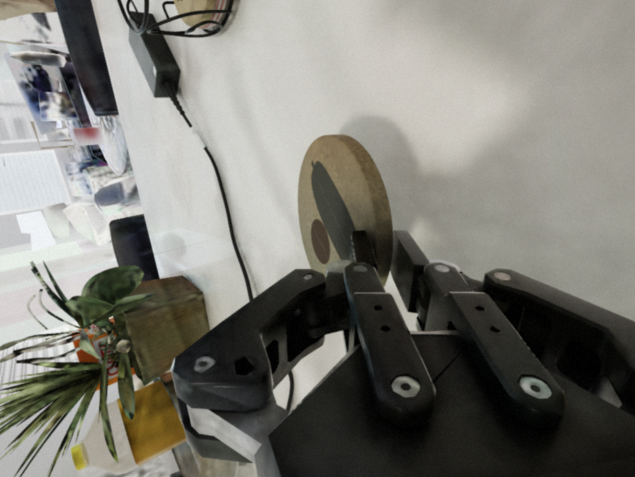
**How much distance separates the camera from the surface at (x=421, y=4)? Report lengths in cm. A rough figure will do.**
Approximately 20 centimetres

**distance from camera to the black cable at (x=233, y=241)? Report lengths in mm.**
Approximately 450 millimetres

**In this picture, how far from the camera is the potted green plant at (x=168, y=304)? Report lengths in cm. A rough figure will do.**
Approximately 58 centimetres

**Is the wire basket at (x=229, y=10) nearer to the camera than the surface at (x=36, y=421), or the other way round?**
The wire basket at (x=229, y=10)

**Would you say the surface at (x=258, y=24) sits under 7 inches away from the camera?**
Nope

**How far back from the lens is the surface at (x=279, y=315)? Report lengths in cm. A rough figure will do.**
Approximately 10 centimetres

